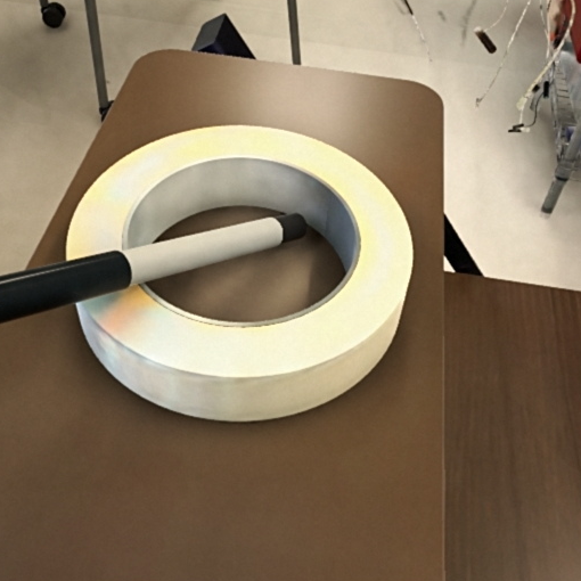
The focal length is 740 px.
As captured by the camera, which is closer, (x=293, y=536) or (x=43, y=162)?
(x=293, y=536)

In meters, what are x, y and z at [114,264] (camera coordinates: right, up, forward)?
(-0.049, 0.007, 0.211)

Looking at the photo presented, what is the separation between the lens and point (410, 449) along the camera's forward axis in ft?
0.730

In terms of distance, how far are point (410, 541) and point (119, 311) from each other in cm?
10.5

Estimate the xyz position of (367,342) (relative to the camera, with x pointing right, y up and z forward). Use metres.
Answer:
(0.023, -0.015, 0.220)

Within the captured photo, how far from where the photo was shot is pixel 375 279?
0.232 meters

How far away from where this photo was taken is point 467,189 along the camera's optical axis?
1593 millimetres

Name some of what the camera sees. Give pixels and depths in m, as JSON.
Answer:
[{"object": "marker", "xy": [218, 251], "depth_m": 0.240}]

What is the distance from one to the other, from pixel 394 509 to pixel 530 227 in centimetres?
141.1

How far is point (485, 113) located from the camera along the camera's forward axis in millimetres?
1786

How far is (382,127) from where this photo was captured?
0.325 metres

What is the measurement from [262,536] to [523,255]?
4.459 feet

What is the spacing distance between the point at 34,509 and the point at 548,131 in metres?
1.752

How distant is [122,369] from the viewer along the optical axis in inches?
8.82

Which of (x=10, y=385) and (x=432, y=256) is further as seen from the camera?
(x=432, y=256)

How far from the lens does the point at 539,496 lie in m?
0.356

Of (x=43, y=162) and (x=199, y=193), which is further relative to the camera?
(x=43, y=162)

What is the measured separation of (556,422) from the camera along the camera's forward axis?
15.08 inches
